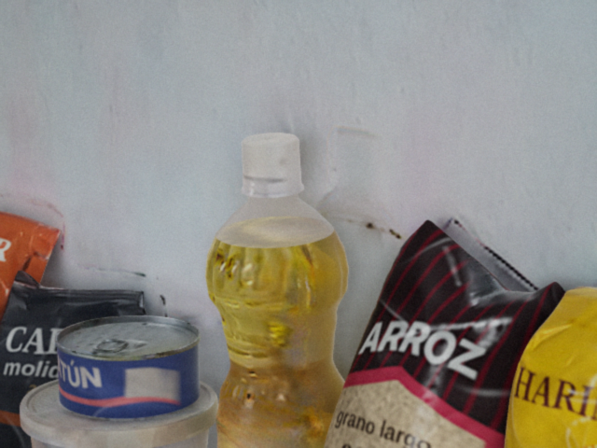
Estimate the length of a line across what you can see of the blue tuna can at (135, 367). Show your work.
Real span ≈ 8.2 cm
Edge pixels: (57, 367), (199, 367)
Apparent span = 199 − 57 = 142 px
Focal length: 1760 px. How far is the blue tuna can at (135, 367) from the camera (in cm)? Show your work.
Distance = focal length × real span / apparent span = 1760 × 8.2 / 142 = 101.6 cm
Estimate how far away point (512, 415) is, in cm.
84.4
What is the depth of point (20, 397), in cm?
111.9
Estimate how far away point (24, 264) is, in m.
1.164
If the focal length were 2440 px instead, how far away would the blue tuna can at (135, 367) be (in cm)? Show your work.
Distance = focal length × real span / apparent span = 2440 × 8.2 / 142 = 140.9 cm
